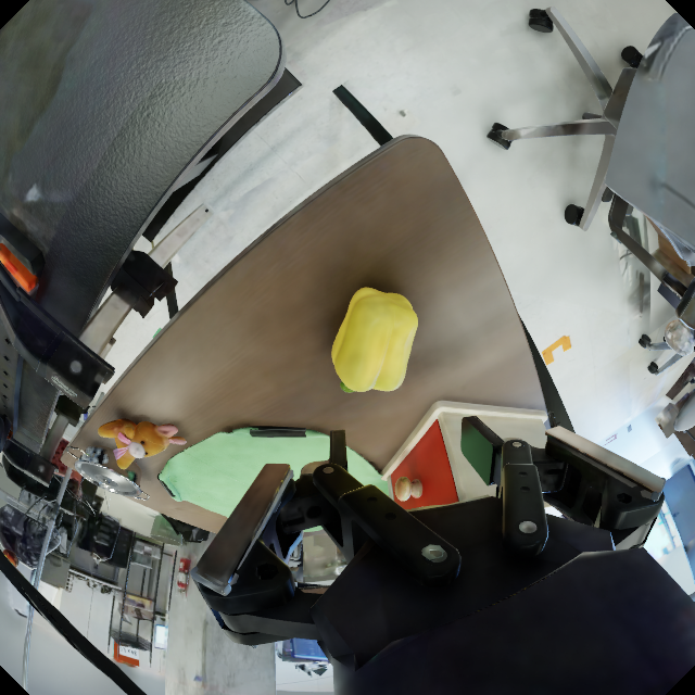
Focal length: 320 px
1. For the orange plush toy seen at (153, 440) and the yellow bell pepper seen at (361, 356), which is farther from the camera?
The orange plush toy.
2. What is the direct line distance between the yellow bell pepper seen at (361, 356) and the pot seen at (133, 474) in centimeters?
Around 34.9 centimetres.
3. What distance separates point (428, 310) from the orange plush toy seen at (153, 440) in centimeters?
Around 27.5 centimetres.
